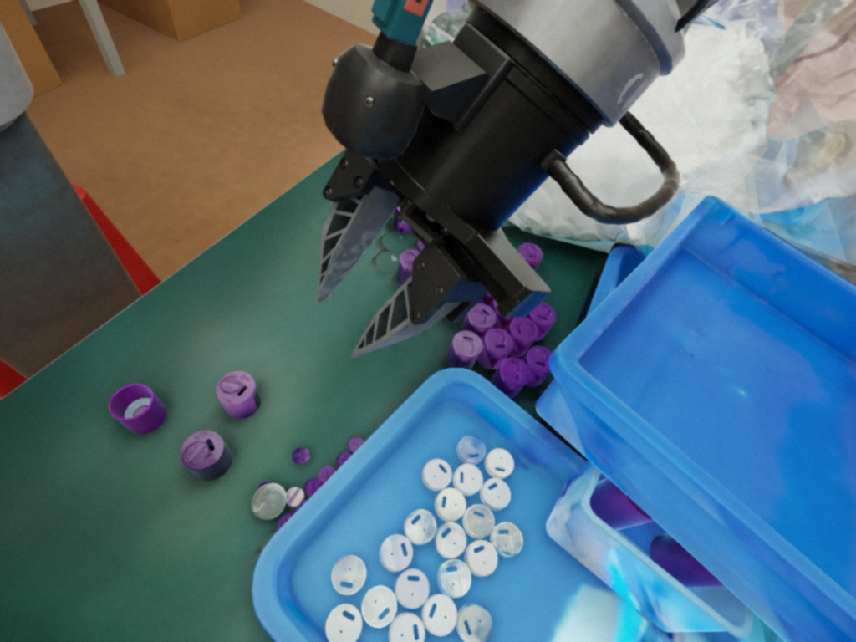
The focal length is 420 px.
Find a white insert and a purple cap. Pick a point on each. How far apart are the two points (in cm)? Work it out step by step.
White insert: pixel (469, 489), depth ≈ 32.5 cm
Purple cap: pixel (147, 420), depth ≈ 30.3 cm
Gap across the image ≈ 24.0 cm
Depth gap = 32.5 − 30.3 = 2.2 cm
Distance = √(gap across the image² + depth gap²) = √(24.0² + 2.2²) = 24.1 cm
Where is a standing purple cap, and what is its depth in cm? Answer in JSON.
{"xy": [527, 330], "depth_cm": 39.6}
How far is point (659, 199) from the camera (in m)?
0.18
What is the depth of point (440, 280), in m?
0.18
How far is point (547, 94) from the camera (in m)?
0.15
